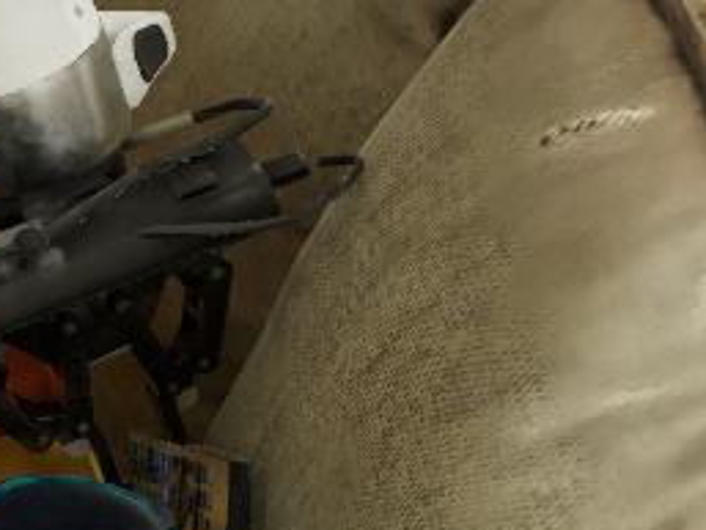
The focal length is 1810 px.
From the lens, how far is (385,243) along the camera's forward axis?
68.3 centimetres

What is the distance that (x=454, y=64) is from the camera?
2.285ft

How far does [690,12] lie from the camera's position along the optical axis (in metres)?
0.64

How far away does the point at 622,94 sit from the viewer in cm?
63.6

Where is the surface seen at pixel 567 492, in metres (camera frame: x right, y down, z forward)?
(0.069, 0.073, 0.578)

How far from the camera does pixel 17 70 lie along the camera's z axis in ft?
2.37

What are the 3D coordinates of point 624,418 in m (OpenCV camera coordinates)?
(0.087, 0.049, 0.578)

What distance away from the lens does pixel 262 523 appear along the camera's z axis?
72.4 centimetres

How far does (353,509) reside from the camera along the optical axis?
2.125ft

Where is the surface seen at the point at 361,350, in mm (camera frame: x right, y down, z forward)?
(3, 32, 674)

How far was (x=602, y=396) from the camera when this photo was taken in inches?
23.08

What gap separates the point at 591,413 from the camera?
1.922 feet
